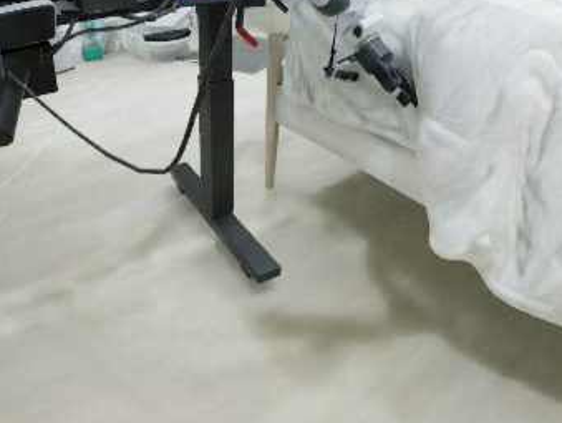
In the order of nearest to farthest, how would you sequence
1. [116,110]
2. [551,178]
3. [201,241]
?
[551,178] → [201,241] → [116,110]

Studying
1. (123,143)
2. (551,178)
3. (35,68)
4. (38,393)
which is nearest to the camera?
(35,68)

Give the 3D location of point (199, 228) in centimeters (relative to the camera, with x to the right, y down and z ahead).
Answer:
(-24.9, 5.2, 134.5)

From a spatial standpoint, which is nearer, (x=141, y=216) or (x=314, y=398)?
(x=314, y=398)

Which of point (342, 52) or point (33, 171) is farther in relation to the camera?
point (33, 171)

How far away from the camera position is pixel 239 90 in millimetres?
2303

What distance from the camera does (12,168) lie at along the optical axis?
153.5 centimetres

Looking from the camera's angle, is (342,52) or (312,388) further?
(342,52)

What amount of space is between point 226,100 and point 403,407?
2.728 feet

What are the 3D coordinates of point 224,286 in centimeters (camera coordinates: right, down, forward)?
(-14.6, 19.8, 115.8)

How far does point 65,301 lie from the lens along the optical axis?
104.6 centimetres

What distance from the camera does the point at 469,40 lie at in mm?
740

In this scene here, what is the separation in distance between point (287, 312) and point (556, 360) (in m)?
0.74

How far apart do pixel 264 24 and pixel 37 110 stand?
4.698 ft

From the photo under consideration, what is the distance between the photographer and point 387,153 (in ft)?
3.57

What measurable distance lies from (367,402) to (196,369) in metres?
0.38

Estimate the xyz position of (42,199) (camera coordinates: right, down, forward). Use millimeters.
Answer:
(-828, -30, 1388)

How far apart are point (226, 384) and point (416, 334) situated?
0.49m

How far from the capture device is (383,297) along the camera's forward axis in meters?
1.16

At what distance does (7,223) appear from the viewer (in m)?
1.27

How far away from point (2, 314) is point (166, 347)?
1.489ft

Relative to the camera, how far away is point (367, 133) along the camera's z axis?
1114mm

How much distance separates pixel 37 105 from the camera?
2050 millimetres
